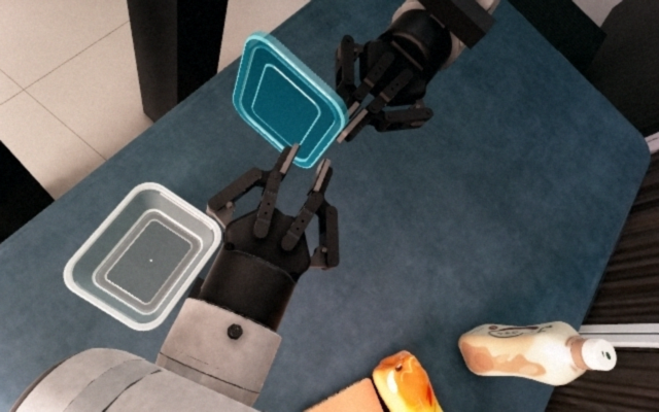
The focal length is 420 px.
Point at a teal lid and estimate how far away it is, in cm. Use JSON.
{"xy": [283, 95], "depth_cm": 41.0}
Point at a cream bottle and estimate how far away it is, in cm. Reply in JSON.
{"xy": [527, 345], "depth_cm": 49.4}
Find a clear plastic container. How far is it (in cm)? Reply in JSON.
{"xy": [148, 233], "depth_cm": 52.3}
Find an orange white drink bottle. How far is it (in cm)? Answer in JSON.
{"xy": [393, 371], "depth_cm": 51.8}
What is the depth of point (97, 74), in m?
1.282
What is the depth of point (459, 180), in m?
0.712
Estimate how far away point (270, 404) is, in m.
0.518
